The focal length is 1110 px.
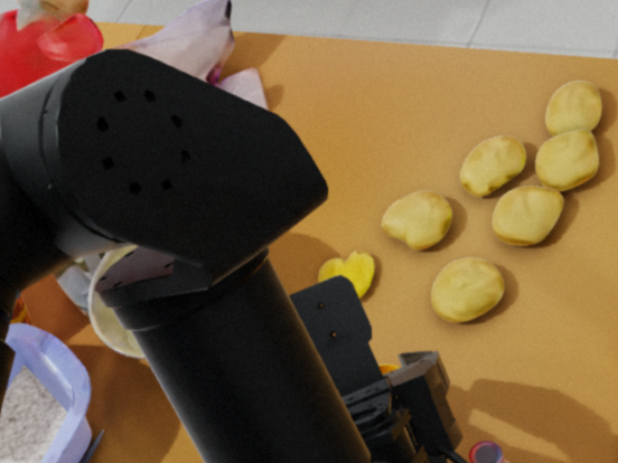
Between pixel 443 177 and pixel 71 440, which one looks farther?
pixel 443 177

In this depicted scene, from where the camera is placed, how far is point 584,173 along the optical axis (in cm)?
102.7

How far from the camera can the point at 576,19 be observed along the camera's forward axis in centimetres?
226.3

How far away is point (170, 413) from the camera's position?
1.005 metres

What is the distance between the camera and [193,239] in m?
0.446

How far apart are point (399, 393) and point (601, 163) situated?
0.427 metres

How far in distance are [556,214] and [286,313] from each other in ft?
1.785

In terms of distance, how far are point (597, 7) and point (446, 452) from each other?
172.9cm

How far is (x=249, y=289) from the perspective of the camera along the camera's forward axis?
0.505 meters

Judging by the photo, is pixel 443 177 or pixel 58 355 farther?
pixel 443 177

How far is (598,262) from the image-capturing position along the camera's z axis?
0.982 meters

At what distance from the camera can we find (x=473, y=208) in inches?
41.70

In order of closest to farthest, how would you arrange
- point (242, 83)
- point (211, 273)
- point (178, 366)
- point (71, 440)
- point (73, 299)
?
point (211, 273) → point (178, 366) → point (71, 440) → point (73, 299) → point (242, 83)

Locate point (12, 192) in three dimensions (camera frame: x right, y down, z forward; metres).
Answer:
(-0.115, -0.015, 0.431)

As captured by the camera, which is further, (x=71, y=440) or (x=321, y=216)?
(x=321, y=216)

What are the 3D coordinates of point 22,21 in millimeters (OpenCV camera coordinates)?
(-293, -215, 1137)

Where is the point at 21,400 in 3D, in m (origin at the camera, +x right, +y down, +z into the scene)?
(-0.262, 0.155, 1.011)

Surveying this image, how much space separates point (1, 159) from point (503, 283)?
624mm

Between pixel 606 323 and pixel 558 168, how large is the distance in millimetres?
164

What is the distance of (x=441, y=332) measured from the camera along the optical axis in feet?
3.214

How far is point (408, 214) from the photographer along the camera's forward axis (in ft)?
3.422

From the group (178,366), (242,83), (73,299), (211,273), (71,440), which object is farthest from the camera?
(242,83)

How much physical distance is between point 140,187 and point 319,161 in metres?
0.732
